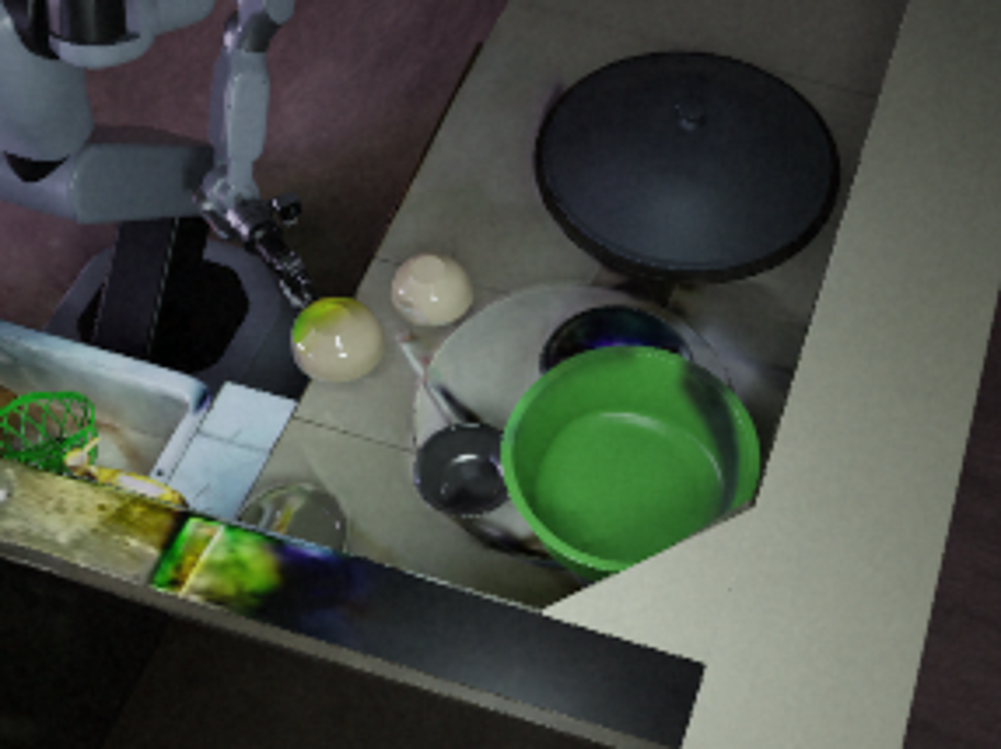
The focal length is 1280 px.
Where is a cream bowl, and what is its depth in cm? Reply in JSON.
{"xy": [449, 295], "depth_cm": 215.3}
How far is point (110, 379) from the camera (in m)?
2.122
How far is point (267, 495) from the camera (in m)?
1.935
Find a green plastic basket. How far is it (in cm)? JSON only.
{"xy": [50, 463], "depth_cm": 189.4}
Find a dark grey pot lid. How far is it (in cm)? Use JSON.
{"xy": [642, 176], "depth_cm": 225.9}
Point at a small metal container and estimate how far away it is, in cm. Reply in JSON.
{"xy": [470, 481], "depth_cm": 200.3}
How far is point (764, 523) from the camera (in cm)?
165.2
